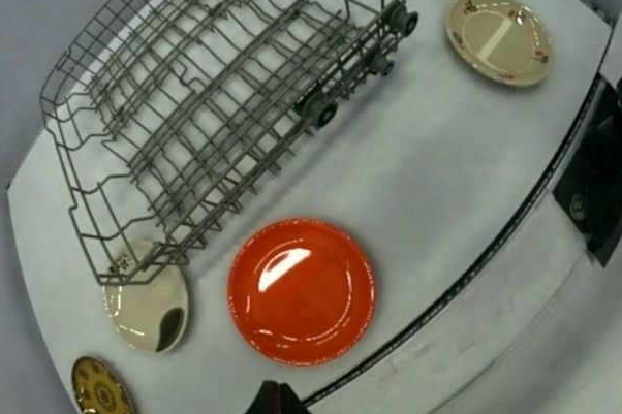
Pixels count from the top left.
How far apart are the jaw tips and the grey wire dish rack seen at (x=318, y=110) in m?

0.193m

Distance, please: fingertips to the red orange plate seen at (x=296, y=300). Report lengths in m.

0.201m

how far from the beige plate seen at (x=493, y=45) are the gripper tips right now
Report lengths in m.

0.400m

Calculate the gripper-frame translation, excluding approach, that aligns the gripper with the point at (x=119, y=409). Report lengths in m.

left 0.229m; down 0.342m

Is the point at (x=285, y=227) within 0.02m of the gripper's line of approach?

nope

Along the gripper's pointing direction, how far is the fingertip plane from the point at (x=119, y=409) in m?

0.124m

Along the line the hand is pointing, how far ahead of the fingertips does the point at (x=285, y=227) lie in m?

0.201m

